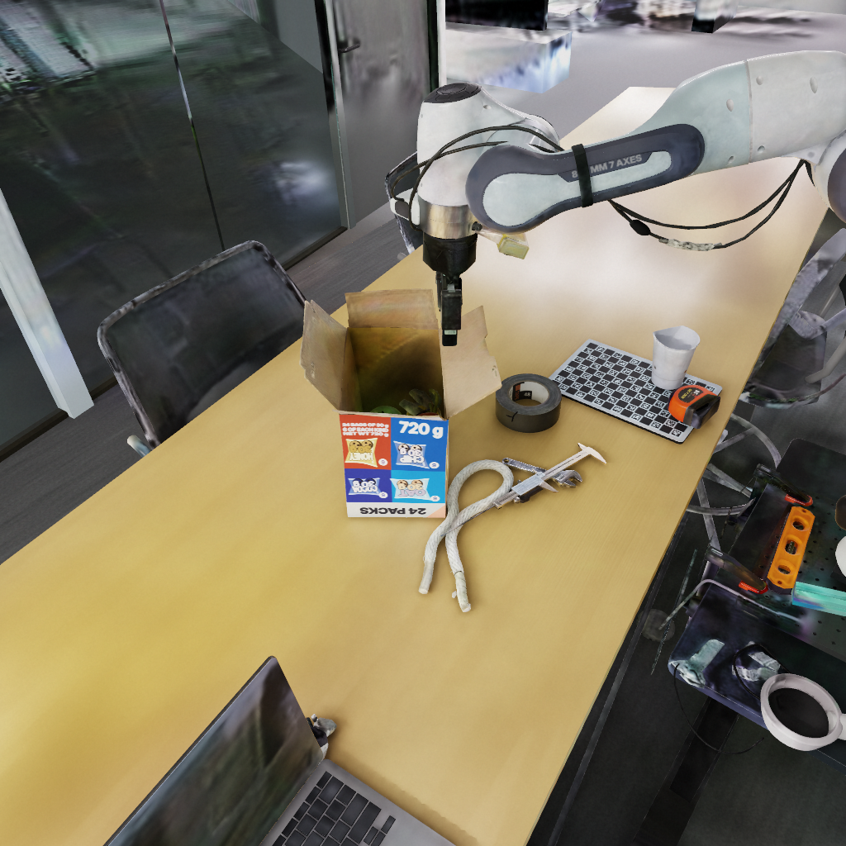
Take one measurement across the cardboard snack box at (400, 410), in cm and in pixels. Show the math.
Real span ≈ 38.2 cm
Opposite edges: (400, 289), (400, 516)
Span in pixels = 516 − 289 = 227 px
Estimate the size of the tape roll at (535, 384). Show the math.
Real span ≈ 12.4 cm
Opposite edges: (495, 403), (560, 403)
Span in pixels = 560 − 495 = 65 px
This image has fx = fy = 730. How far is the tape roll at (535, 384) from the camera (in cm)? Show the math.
Depth = focal length × real span ÷ span in pixels = 730 × 12.4 ÷ 65 = 139.3 cm
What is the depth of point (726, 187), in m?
2.15
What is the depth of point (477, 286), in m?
1.79
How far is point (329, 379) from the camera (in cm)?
111.5
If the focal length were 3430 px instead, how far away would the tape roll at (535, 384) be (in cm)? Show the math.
Depth = focal length × real span ÷ span in pixels = 3430 × 12.4 ÷ 65 = 654.3 cm
